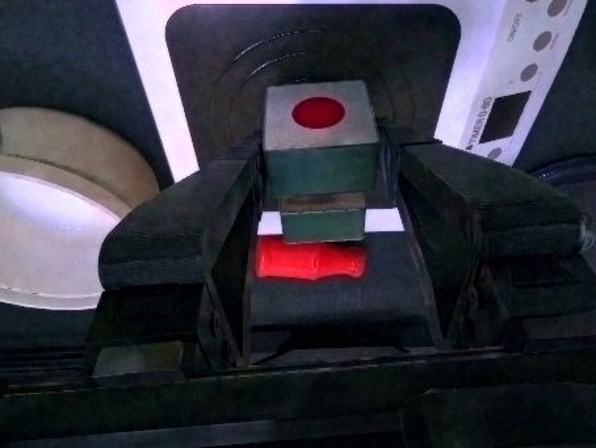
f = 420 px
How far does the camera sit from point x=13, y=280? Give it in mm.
260 mm
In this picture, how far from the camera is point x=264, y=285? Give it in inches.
14.2 in
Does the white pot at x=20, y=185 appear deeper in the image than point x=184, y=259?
yes
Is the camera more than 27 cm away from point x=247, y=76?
no
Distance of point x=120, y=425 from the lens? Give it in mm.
68 mm
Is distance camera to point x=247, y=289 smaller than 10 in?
yes
